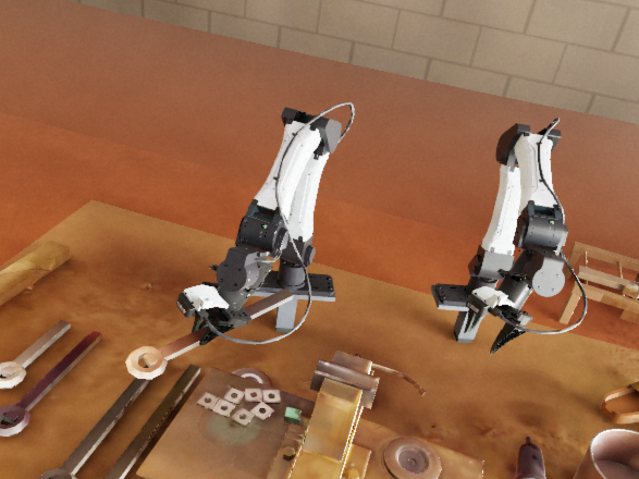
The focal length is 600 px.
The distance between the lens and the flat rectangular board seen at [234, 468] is 96.6 cm.
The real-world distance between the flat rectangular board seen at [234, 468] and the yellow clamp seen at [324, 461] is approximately 15.0 cm.
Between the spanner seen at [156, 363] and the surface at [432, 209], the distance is 129.3 cm.
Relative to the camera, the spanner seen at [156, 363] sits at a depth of 107.1 cm.
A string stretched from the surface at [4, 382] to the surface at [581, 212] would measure 197.0 cm.
